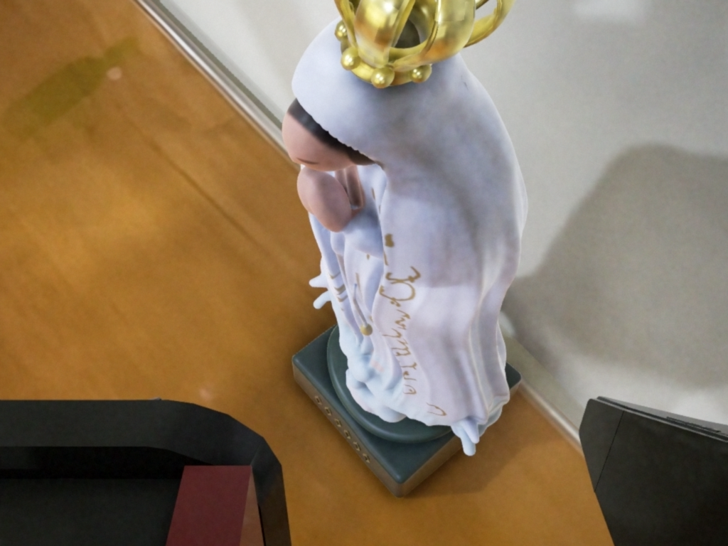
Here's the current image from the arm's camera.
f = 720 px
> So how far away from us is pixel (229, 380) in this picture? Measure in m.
Pixel (229, 380) sits about 0.371 m away.
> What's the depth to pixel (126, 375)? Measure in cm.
The camera is 37.5 cm from pixel (126, 375).
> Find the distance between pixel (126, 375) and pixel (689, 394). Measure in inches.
I'd say 10.5 in.
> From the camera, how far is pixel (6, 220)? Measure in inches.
About 16.3 in from the camera.
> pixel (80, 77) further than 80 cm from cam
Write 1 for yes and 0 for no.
0
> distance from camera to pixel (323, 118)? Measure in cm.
Estimated at 10.6 cm.
